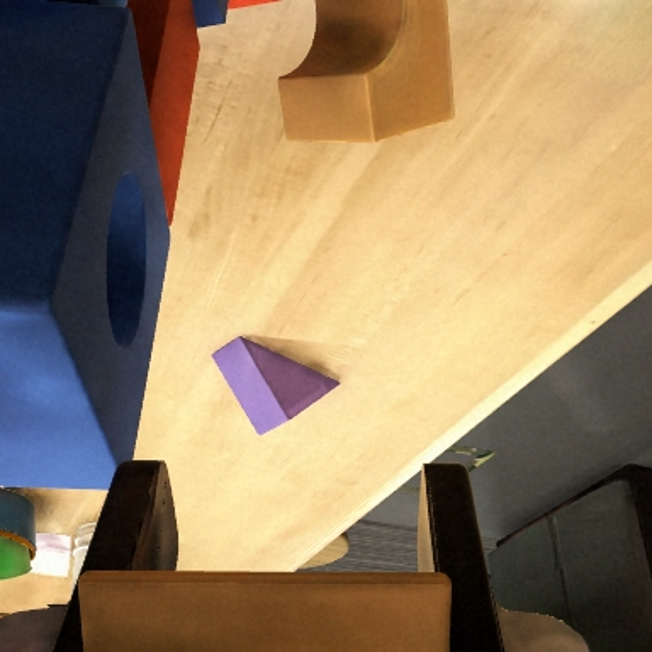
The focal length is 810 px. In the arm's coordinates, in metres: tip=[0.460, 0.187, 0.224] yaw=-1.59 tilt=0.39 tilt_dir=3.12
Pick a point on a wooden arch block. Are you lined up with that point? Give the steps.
Wooden arch block: pixel (352, 73)
Going straight down, the gripper lands: above the picture
Offset right in the picture ~ 0.009 m
Offset up in the picture ~ -0.021 m
Picture right, in the arm's axes = (cos(yaw), sin(yaw)) = (cos(-1.59), sin(-1.59)) = (-0.019, -1.000)
Picture up, in the arm's axes = (-sin(yaw), cos(yaw)) = (1.000, -0.019)
Move = offset right * picture right + offset up * picture up = 0.009 * (-0.019, -1.000) + (-0.021) * (1.000, -0.019) = (-0.021, -0.009) m
New position = tip + move = (0.460, 0.187) + (-0.021, -0.009) = (0.439, 0.178) m
Distance to move = sqrt((-0.021)**2 + (-0.009)**2) = 0.023 m
Lined up (within 0.02 m)? 0.023 >= 0.02, so no
